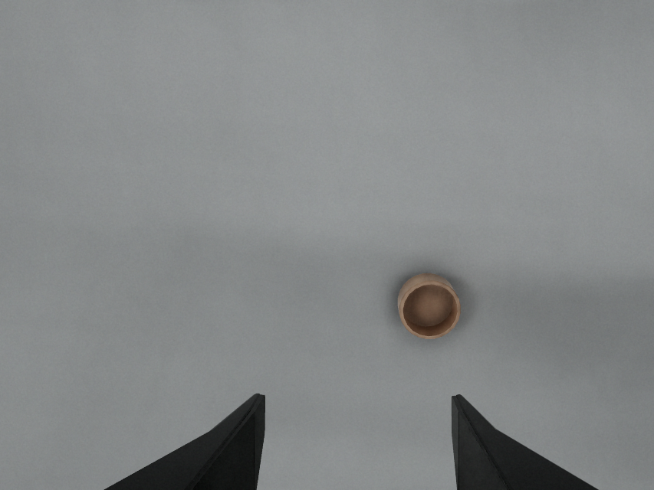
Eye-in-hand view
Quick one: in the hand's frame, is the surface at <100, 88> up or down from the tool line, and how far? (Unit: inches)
Move 5.1in up.
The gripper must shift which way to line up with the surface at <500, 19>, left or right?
Should be right.
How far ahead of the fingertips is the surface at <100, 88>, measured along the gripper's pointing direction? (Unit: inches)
4.7in along the approach axis.
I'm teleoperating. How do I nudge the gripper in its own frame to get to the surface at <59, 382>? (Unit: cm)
It's 17.1cm left, 2.7cm down and 14.6cm forward in the gripper's frame.
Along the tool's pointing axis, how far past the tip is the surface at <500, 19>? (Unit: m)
0.118m along the approach axis.
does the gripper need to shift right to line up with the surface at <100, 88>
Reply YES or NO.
NO
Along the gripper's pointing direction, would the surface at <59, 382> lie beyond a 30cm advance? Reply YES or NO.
NO
